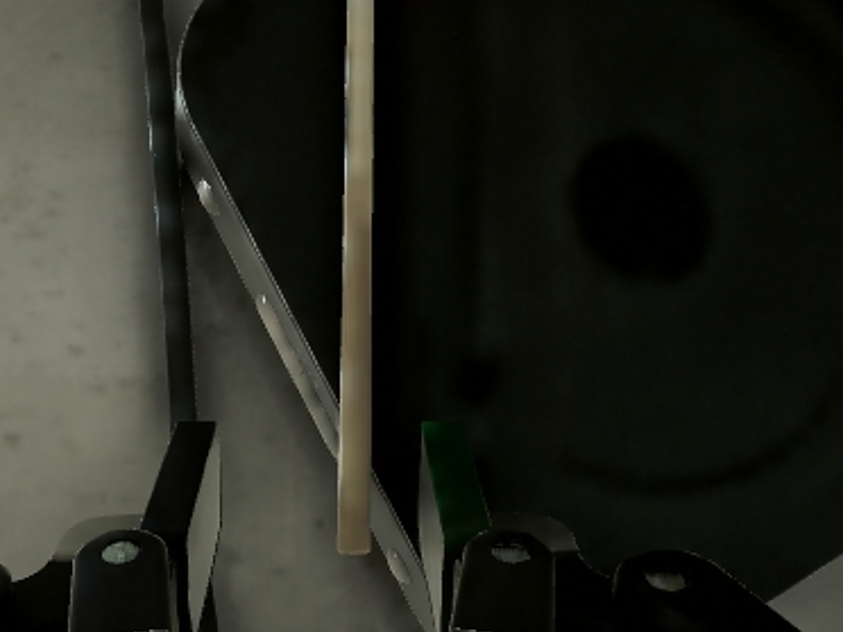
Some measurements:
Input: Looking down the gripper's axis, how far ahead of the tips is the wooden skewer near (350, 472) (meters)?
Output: 0.010 meters.
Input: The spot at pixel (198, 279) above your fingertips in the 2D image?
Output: Yes.
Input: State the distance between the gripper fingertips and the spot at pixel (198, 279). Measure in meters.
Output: 0.077 meters.
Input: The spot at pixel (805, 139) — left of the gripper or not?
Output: No.
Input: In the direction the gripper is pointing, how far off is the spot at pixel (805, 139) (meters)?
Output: 0.078 meters.
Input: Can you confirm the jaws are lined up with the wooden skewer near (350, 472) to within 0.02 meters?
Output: Yes.
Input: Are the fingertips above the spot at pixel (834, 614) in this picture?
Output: Yes.
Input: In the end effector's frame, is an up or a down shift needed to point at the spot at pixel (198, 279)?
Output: Up.
